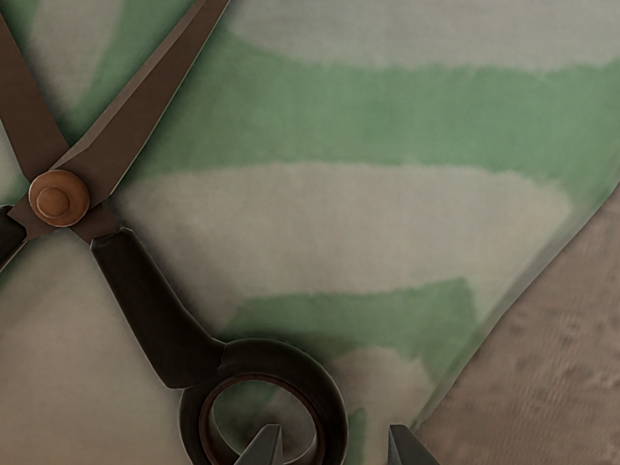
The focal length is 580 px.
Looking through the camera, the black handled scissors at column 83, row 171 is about 9.6 cm away.
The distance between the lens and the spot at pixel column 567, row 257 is 11.1 cm.
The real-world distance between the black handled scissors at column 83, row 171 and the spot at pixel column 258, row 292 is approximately 3.9 cm.
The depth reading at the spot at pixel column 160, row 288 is 10.3 cm.
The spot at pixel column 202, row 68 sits 9.7 cm from the camera.
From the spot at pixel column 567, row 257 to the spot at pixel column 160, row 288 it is 7.5 cm.
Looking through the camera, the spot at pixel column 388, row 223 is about 10.8 cm away.
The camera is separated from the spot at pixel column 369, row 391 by 12.2 cm.
